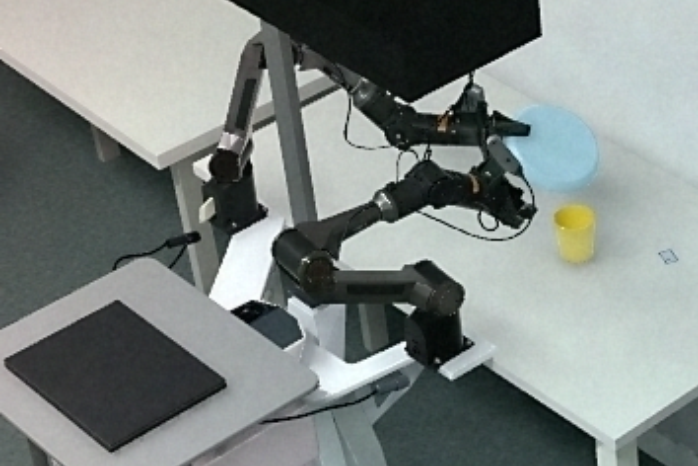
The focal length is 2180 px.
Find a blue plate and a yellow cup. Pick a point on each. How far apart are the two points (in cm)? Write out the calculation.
Blue plate: pixel (566, 156), depth ≈ 388.5 cm
Yellow cup: pixel (580, 245), depth ≈ 389.0 cm
Offset across the image ≈ 16.0 cm
Depth offset = 389.0 - 388.5 = 0.5 cm
Distance = √(offset across the image² + depth offset²) = √(16.0² + 0.5²) = 16.0 cm
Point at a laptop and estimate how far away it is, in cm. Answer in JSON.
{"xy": [85, 382], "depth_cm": 358.6}
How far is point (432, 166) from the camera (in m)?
3.51
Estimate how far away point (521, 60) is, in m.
4.31
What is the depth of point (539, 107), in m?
3.91
